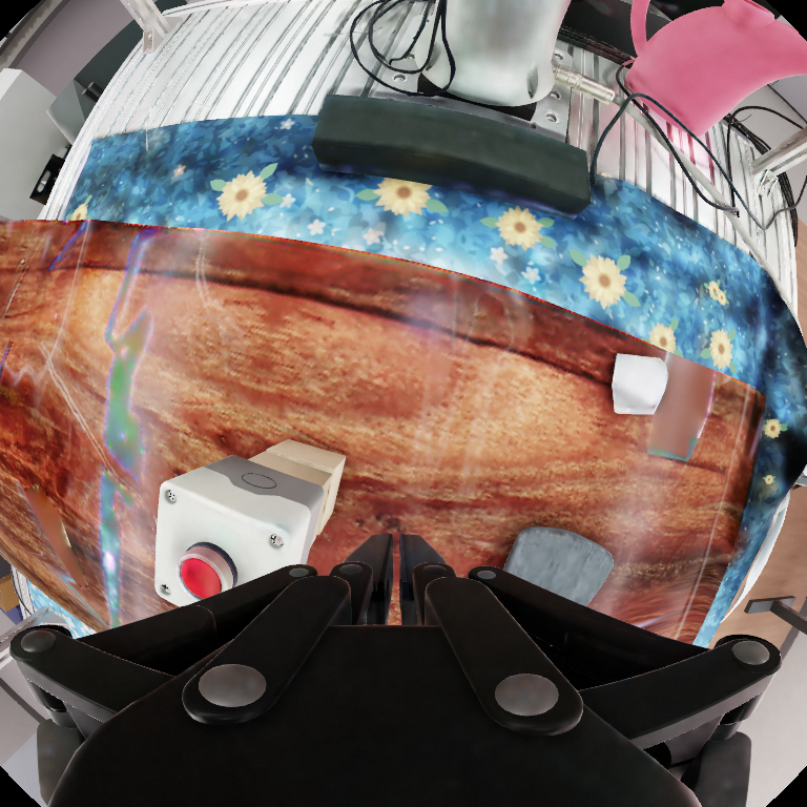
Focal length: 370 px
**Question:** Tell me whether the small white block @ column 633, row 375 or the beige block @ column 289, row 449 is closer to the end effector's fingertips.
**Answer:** The nearer one: the beige block.

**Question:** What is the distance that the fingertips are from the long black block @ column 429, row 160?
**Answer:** The fingertips are 32.3 centimeters from the long black block @ column 429, row 160.

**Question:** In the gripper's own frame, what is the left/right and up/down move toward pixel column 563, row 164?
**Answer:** To line the gripper up with pixel column 563, row 164 in its own frame, it should move 15.6 centimeters right and 28.0 centimeters up.

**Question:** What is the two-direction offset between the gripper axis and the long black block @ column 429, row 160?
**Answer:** To center the long black block @ column 429, row 160 on the tool axis, the gripper moves 2.6 centimeters right and 27.2 centimeters up.

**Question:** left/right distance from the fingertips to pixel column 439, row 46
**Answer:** Estimate: 3.9 centimeters right.

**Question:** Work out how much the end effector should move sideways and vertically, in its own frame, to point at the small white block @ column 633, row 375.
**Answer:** To line the gripper up with the small white block @ column 633, row 375 in its own frame, it should move 23.7 centimeters right and 7.8 centimeters up.

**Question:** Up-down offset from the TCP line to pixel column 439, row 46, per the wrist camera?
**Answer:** 41.2 centimeters up in the tool frame.

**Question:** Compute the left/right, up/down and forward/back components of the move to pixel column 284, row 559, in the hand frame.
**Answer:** Should be 5.1 centimeters left, 1.7 centimeters down and 2.8 centimeters forward.

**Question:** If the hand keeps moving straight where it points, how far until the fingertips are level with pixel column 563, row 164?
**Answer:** Still 16.6 centimeters.

